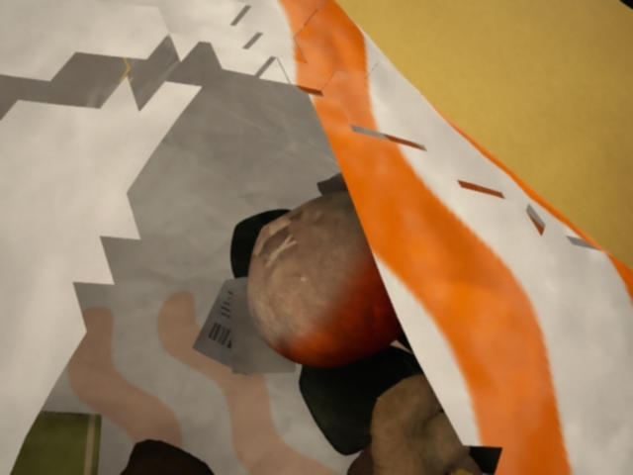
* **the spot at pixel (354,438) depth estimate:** 26 cm.
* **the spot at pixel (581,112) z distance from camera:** 53 cm.
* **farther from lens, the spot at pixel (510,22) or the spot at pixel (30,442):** The spot at pixel (510,22).
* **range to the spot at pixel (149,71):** 25 cm.
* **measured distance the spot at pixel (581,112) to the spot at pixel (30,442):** 50 cm.
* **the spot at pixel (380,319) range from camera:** 23 cm.
